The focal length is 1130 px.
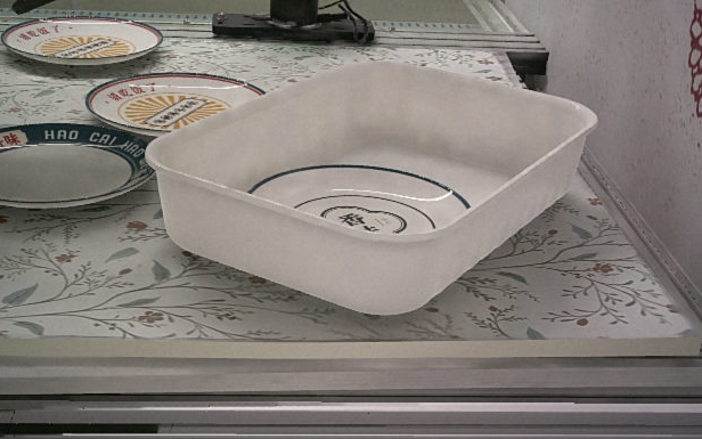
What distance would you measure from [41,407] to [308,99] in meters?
0.413

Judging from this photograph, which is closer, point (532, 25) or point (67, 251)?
point (67, 251)

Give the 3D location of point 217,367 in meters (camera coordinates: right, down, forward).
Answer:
(-0.085, 0.094, 0.717)

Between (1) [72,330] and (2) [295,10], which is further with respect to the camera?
(2) [295,10]

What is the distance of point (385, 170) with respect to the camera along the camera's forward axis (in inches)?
37.43

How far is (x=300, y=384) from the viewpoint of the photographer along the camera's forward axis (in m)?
0.695

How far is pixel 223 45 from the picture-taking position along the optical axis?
4.444 feet

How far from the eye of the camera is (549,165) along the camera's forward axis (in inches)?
34.81

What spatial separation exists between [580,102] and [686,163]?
31.3 cm

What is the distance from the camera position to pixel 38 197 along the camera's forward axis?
898 millimetres

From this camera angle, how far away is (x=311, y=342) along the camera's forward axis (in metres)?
0.730

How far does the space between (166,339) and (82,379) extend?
67mm

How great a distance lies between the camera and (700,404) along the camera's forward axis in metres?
0.728

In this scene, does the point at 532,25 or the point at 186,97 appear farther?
the point at 532,25

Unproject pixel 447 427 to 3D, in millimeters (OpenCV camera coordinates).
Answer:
(61, 131, 712)

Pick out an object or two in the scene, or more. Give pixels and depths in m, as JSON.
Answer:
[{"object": "white plate", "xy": [66, 168], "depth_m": 0.958}, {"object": "white plastic bin", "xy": [263, 138], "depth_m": 0.949}]

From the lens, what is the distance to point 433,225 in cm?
88.3

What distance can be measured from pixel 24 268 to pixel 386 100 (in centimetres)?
40.7
